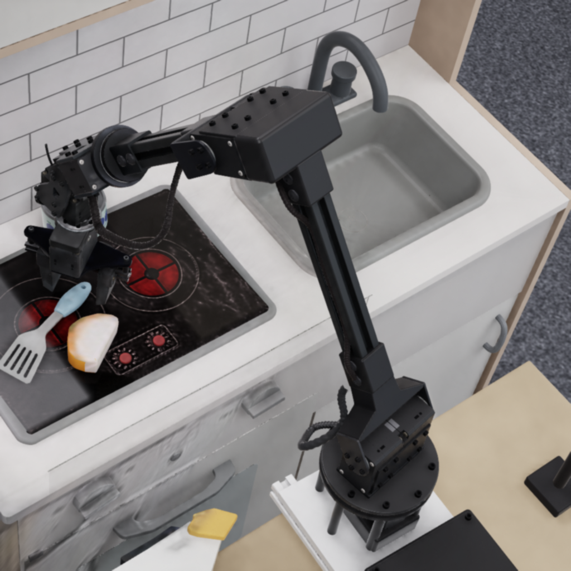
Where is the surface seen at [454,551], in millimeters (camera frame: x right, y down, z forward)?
(129, 204, 1014)

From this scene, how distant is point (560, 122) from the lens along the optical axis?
7.479ft

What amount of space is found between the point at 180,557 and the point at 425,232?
45.6cm

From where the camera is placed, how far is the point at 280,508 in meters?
1.088

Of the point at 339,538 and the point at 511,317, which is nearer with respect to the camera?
the point at 339,538

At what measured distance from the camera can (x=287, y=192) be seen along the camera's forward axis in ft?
2.912

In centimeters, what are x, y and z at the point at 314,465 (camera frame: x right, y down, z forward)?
(3.5, 21.3, 156.7)

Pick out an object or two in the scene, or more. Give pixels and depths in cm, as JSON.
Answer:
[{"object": "food", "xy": [100, 334], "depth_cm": 122.2}, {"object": "spatula", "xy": [37, 338], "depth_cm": 121.4}]

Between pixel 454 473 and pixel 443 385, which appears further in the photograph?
pixel 443 385

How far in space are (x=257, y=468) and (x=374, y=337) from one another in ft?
1.773

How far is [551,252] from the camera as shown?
6.881 feet

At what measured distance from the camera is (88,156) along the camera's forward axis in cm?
104.0

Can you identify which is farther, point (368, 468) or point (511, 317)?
point (511, 317)

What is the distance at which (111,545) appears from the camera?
1.346 m

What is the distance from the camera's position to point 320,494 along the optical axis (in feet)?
3.531

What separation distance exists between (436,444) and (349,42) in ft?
1.370

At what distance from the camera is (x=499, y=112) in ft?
7.465

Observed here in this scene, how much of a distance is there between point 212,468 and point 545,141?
3.630ft
